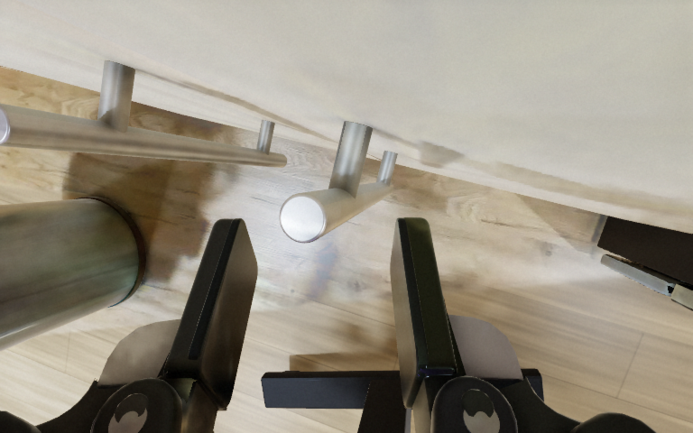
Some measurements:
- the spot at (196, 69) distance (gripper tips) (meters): 0.051
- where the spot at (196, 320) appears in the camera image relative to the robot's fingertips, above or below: below
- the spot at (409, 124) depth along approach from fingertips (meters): 0.013
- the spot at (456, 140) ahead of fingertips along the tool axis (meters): 0.017
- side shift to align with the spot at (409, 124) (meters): right 0.021
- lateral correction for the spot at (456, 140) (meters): right 0.034
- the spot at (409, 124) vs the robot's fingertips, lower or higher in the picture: higher
